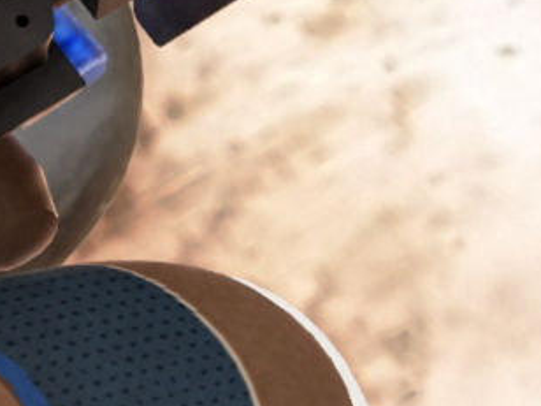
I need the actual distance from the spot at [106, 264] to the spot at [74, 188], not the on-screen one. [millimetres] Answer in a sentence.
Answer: A string stretched from the spot at [106, 264] to the spot at [74, 188] would measure 65 mm.
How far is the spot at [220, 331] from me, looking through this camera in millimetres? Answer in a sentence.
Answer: Seen from the camera, the spot at [220, 331] lies at a depth of 980 mm.
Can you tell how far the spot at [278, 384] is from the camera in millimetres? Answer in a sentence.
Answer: The spot at [278, 384] lies at roughly 976 mm from the camera.
